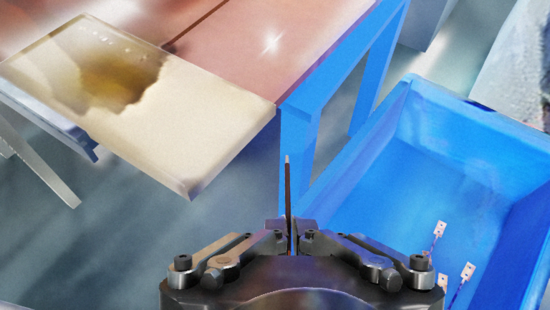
Operator: Please report the distance between the lens and the wires located at (467, 271).
A. 89.8 cm B. 23.8 cm C. 57.6 cm D. 37.0 cm
Robot: C
Operator: The spot at (179, 59) and the wires located at (467, 271): distance?
A. 54.5 cm B. 29.3 cm
Robot: A
Operator: Find the distance between the spot at (179, 59) and the camera.
A. 62.2 cm B. 31.3 cm C. 15.7 cm D. 7.9 cm
Robot: B
Operator: How much distance lies between the spot at (18, 7) and the spot at (123, 266), point to point?
A. 138.7 cm B. 248.4 cm C. 77.5 cm
Robot: C
Operator: What's the range from the camera to the spot at (322, 237)?
A. 8.4 cm B. 4.7 cm C. 14.8 cm D. 2.7 cm
Robot: C
Operator: Find the real distance, not the image one, between the spot at (89, 110) and the spot at (102, 11).
A. 42.6 cm B. 24.4 cm C. 14.0 cm
Robot: C
